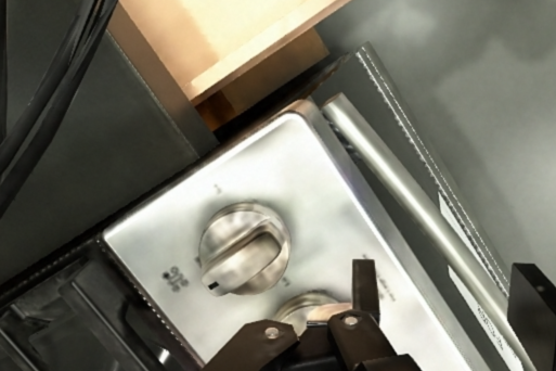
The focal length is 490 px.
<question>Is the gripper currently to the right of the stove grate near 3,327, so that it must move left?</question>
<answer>yes</answer>
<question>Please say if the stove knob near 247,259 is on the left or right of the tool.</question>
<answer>left</answer>
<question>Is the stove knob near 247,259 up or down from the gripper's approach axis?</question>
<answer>down</answer>
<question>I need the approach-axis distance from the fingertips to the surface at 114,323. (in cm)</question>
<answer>9.3 centimetres</answer>
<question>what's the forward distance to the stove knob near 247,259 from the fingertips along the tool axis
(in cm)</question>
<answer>7.8 centimetres</answer>
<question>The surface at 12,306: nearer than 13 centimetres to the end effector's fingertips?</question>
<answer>no</answer>
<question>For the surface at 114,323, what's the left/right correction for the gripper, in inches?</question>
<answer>6.3 inches left</answer>
